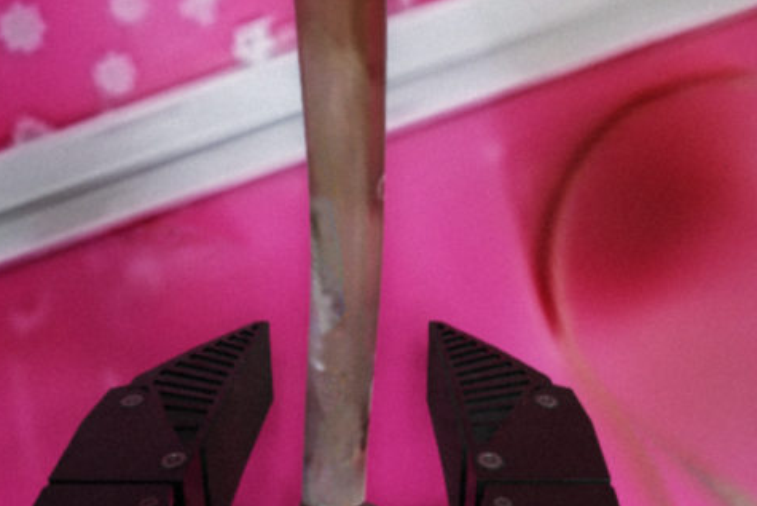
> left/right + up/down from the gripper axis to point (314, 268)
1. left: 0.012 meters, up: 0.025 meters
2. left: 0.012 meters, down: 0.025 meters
1
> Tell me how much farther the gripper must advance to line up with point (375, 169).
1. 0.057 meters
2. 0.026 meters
2
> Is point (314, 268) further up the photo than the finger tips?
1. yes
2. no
1
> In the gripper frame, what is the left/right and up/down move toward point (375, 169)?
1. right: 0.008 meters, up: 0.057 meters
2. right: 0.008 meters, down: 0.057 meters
1
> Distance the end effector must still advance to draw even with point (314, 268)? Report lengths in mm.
18 millimeters
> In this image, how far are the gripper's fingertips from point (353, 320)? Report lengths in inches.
0.5 inches
